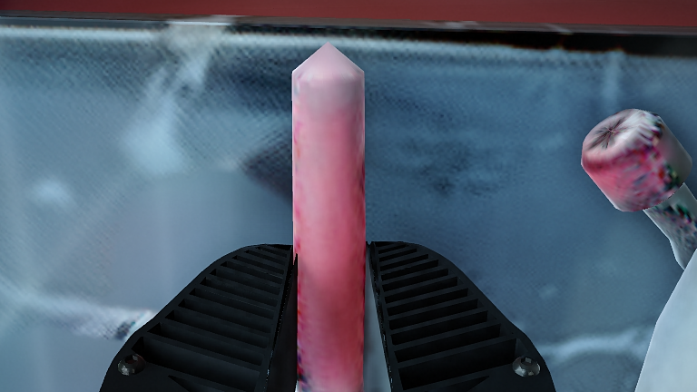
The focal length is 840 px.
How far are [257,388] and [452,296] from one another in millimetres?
38

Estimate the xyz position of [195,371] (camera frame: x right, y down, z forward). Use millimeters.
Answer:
(-23, 26, 125)

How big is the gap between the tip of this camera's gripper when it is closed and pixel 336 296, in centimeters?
1.3

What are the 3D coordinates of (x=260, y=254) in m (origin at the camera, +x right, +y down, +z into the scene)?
(-0.016, 0.010, 0.148)

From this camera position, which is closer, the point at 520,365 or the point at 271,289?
the point at 520,365

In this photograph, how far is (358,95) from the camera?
5.39 inches

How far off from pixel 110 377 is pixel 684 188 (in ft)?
0.339

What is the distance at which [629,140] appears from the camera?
143 millimetres

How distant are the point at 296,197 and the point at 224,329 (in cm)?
2.7

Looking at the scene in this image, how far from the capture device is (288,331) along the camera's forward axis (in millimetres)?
138

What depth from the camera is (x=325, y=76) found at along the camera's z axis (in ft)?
0.438

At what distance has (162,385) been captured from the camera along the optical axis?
117mm

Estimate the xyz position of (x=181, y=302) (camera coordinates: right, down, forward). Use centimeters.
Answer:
(-2.7, 1.7, 13.5)

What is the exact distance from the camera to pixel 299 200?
0.144 metres

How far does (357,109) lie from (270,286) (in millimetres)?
33

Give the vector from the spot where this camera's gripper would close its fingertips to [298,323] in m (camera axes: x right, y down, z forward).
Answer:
(-0.006, 0.005, -0.008)

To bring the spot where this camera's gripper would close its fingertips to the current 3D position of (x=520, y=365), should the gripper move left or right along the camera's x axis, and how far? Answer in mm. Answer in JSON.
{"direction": "right", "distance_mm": 28}

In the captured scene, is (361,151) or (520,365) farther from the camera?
(361,151)

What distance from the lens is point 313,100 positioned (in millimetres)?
135

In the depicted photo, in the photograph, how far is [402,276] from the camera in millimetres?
140

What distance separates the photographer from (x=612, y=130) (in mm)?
149

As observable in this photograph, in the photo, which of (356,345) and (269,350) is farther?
(356,345)

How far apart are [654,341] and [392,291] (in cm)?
4.8
